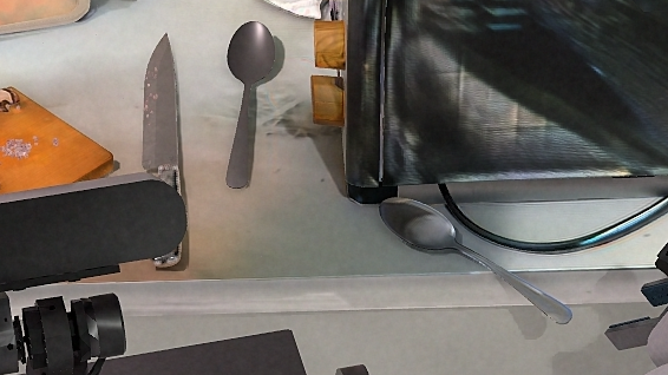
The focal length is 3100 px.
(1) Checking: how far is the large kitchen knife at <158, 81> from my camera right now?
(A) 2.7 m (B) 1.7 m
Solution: A
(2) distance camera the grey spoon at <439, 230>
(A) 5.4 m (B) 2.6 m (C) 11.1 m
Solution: B
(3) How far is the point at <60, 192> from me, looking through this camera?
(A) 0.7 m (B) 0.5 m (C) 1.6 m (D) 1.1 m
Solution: C
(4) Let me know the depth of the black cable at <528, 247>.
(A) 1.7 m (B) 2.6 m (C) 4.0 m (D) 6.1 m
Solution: B
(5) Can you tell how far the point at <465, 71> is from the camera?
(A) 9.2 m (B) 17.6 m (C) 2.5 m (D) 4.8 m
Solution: C
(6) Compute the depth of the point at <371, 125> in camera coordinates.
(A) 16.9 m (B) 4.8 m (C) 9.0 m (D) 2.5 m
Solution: D
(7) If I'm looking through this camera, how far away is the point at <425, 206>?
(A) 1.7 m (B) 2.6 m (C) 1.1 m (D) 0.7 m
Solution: B
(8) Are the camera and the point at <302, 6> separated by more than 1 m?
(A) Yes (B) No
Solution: A
